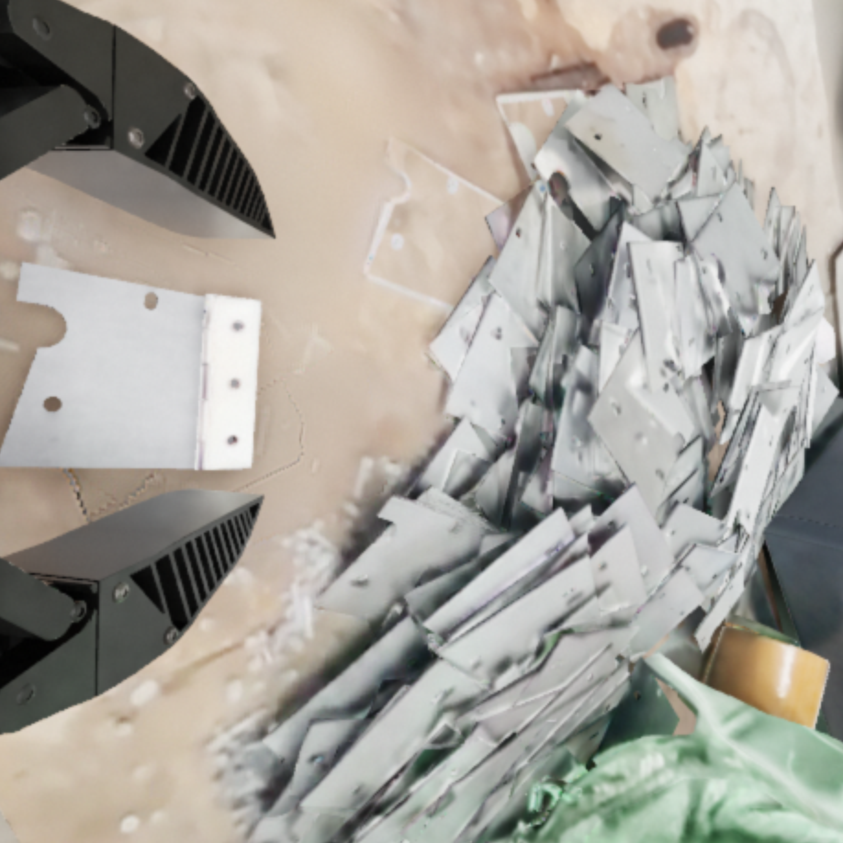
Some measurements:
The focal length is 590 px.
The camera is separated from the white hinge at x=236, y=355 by 20 centimetres.
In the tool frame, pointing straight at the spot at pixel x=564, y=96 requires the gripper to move up.
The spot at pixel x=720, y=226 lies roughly 24 centimetres from the fingertips.
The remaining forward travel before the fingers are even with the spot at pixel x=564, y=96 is 14 centimetres.
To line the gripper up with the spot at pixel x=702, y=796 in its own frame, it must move 17 centimetres down.
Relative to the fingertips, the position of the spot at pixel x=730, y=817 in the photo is lower.
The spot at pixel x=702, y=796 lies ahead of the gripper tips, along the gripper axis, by 8 centimetres.
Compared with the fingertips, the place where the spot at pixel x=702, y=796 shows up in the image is lower.
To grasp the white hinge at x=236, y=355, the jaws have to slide left.
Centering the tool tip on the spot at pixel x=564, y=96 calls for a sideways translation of 10 centimetres right.
